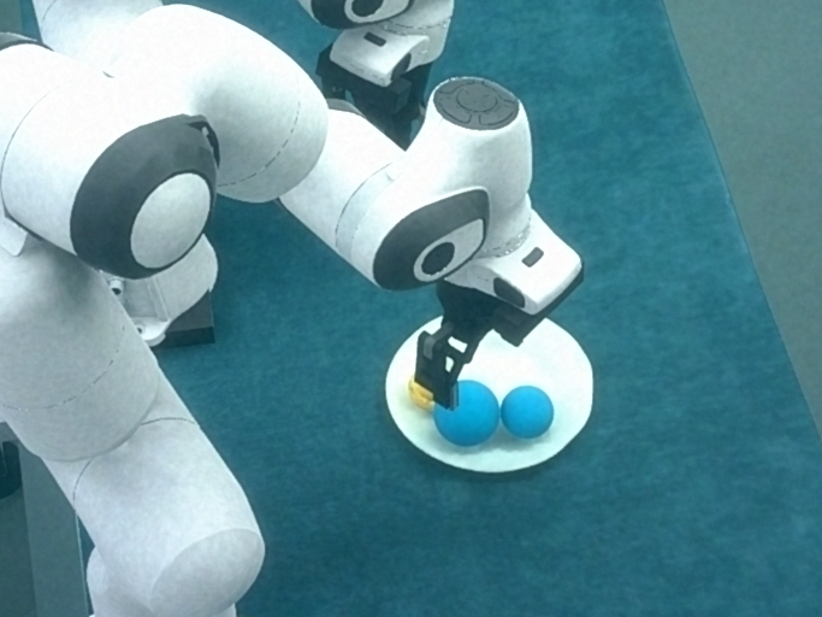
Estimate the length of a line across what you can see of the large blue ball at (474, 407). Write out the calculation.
True span ≈ 6.2 cm
Edge pixels: (444, 438), (492, 390)
Span in the image = √((492 − 444)² + (438 − 390)²) = 68 px
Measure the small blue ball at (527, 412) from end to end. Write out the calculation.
True span ≈ 4.9 cm
Edge pixels: (527, 384), (527, 438)
Span in the image = 438 − 384 = 54 px
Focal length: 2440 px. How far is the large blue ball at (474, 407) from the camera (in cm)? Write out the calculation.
Depth = focal length × true span / span in the image = 2440 × 6.2 / 68 = 222.5 cm
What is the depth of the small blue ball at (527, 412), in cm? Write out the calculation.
Depth = focal length × true span / span in the image = 2440 × 4.9 / 54 = 221.4 cm
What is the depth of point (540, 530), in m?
2.217
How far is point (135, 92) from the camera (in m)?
1.593
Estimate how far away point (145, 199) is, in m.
1.523
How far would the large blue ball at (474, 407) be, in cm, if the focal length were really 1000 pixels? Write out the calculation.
Depth = focal length × true span / span in the image = 1000 × 6.2 / 68 = 91.2 cm
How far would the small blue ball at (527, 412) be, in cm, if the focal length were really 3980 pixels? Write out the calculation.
Depth = focal length × true span / span in the image = 3980 × 4.9 / 54 = 361.1 cm
